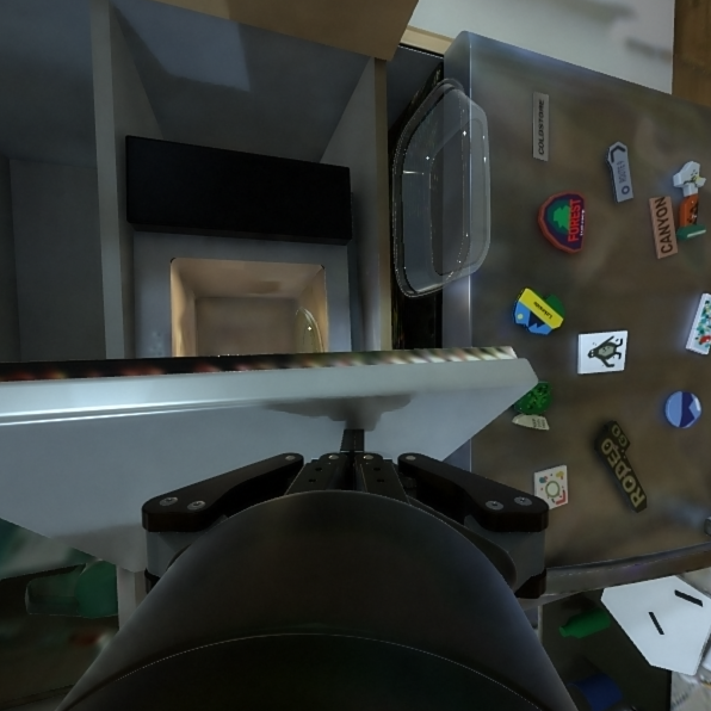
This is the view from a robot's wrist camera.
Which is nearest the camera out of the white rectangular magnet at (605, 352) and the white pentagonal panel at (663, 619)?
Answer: white rectangular magnet
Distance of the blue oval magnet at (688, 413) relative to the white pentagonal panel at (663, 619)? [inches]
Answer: 28.5
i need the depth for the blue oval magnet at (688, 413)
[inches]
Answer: 21.3
